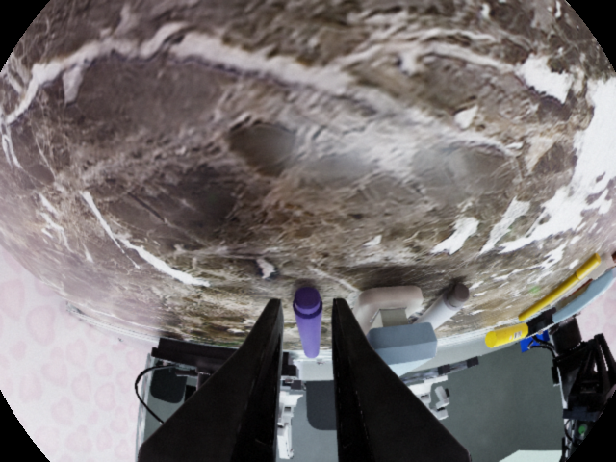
- Quick one: depth of the point at (x=288, y=243) in metres? A rough figure will do.
- 0.08 m
- Depth estimate for the light grey marker near (x=443, y=308), please. Use metres. A rough figure will do.
- 0.12 m
- is the small yellow cylinder near (x=490, y=338) more distant from the lens than the purple marker near (x=311, y=331)
- yep
